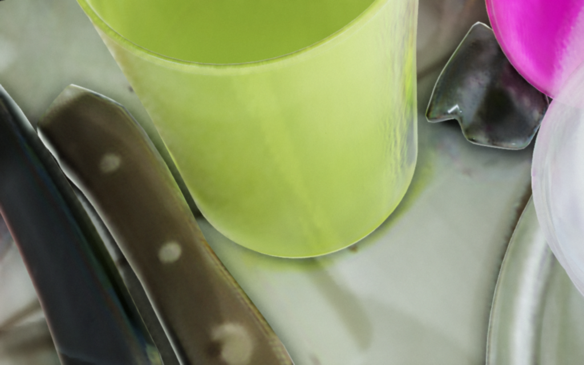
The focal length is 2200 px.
1. Could you tell me how far apart the spot at pixel (150, 221) and the kitchen knife seen at (109, 145) really are? A rough figure will do. Don't use digits.
three centimetres
2. Which object lies further away from the lens, the spot at pixel (234, 43) or the spot at pixel (304, 55)?
the spot at pixel (234, 43)
3. Estimate the distance between the camera and the kitchen knife seen at (109, 145). A rough figure will do. Don't use digits.
sixty-five centimetres
4. I want to know how far the spot at pixel (494, 353) is from the camera. A rough figure will do. Don't use digits.
sixty-one centimetres
5. Using depth, how far is the spot at pixel (234, 43) from the spot at pixel (514, 316)? A rough figure will do. Don't use digits.
twelve centimetres
